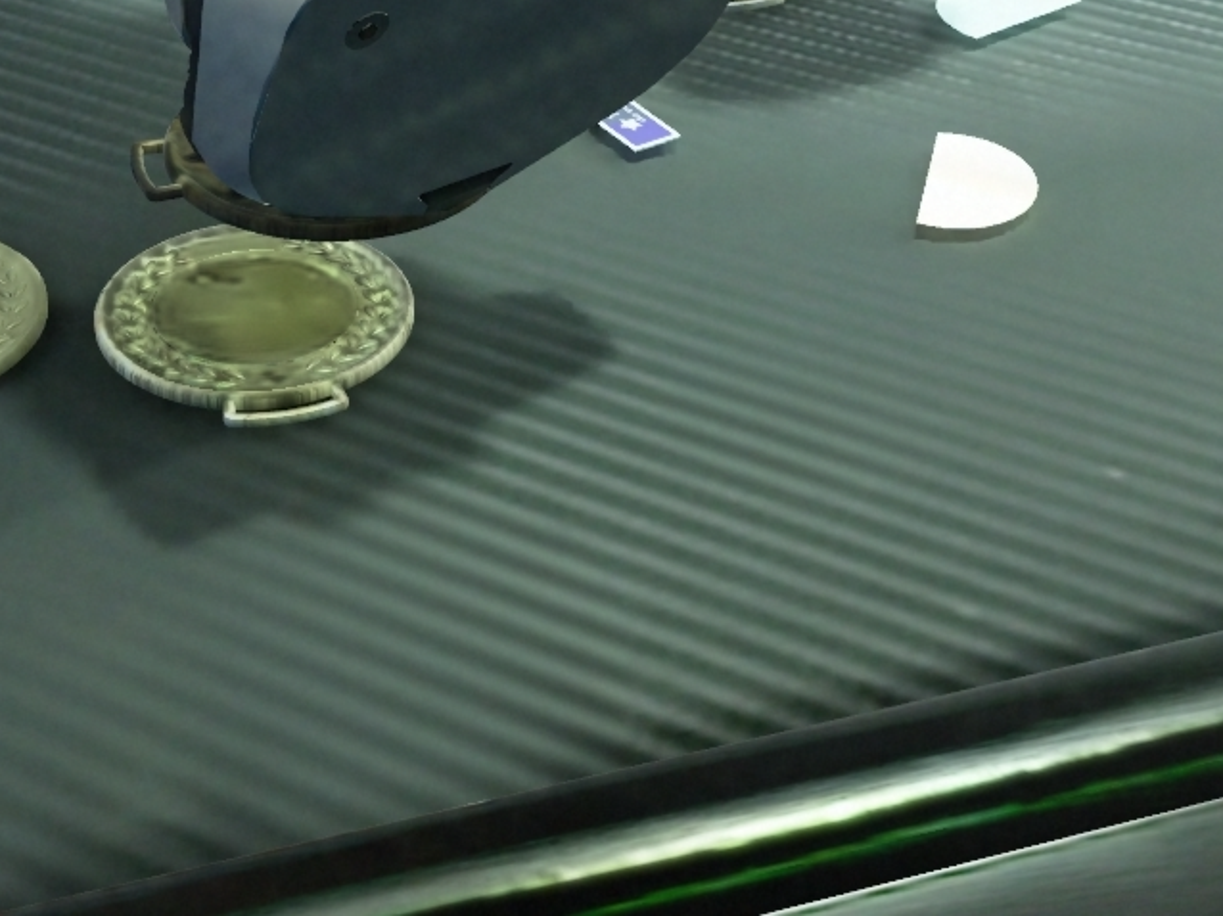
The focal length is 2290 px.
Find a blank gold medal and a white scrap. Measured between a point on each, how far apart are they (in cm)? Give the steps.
Blank gold medal: at (181, 319), depth ≈ 26.8 cm
White scrap: at (957, 202), depth ≈ 29.2 cm
Gap across the image ≈ 9.6 cm
Depth gap = 29.2 - 26.8 = 2.4 cm
Total distance = √(gap across the image² + depth gap²) = √(9.6² + 2.4²) = 9.9 cm
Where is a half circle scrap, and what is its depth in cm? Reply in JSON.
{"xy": [961, 8], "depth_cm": 33.9}
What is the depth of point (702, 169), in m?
0.30
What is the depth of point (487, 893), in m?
0.18
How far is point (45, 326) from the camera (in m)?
0.27
